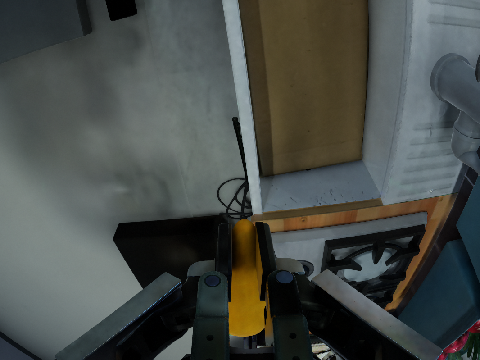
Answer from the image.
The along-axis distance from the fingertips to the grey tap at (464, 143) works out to 6.4 cm.
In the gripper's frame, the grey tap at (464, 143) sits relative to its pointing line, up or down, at 3.5 cm up.
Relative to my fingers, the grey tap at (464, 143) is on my right.
